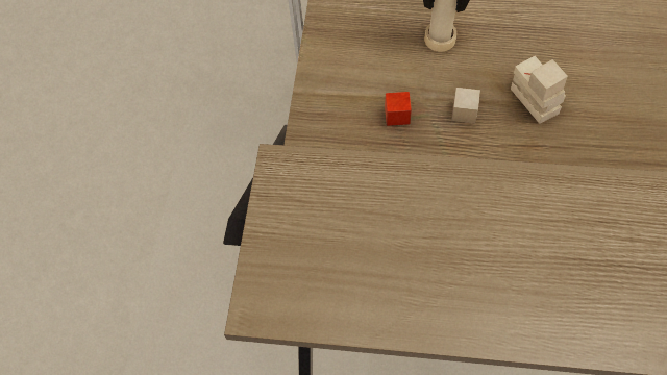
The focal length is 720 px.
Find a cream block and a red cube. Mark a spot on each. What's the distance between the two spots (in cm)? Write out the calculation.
Cream block: at (467, 114), depth ≈ 87.5 cm
Red cube: at (397, 117), depth ≈ 87.8 cm
Gap in the image plane ≈ 8.4 cm
Depth gap = 87.8 - 87.5 = 0.3 cm
Distance = √(gap in the image plane² + depth gap²) = √(8.4² + 0.3²) = 8.4 cm
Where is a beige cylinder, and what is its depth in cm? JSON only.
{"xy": [442, 34], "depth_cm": 92.5}
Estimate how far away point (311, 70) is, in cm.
94.0
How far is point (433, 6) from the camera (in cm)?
89.4
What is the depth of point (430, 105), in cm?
90.6
